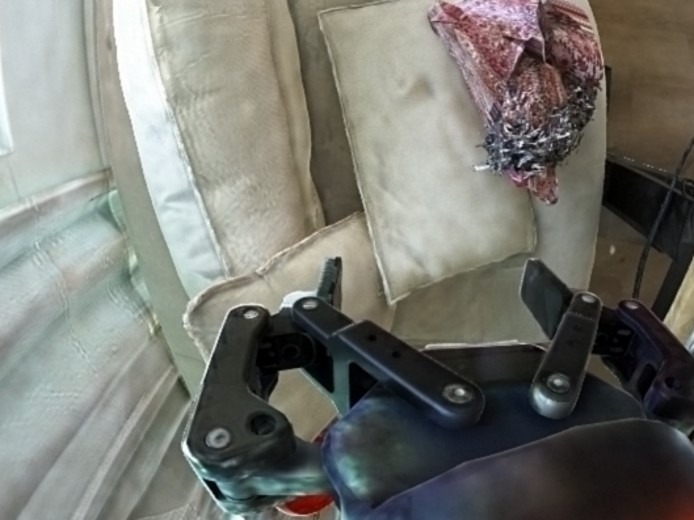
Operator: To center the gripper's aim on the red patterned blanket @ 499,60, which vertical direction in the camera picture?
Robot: Up.
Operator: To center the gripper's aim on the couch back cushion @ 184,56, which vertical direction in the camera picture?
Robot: Up.
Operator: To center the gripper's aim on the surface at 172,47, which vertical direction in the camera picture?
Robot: Up.
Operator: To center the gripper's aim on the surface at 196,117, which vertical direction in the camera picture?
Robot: Up.
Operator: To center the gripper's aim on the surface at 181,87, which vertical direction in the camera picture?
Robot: Up.
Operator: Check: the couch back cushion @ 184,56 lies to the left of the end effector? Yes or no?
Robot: Yes.
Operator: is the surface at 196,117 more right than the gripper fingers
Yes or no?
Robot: No.
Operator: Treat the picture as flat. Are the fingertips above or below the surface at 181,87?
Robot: Below.
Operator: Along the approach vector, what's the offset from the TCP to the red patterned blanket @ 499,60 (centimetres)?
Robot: Approximately 35 centimetres.
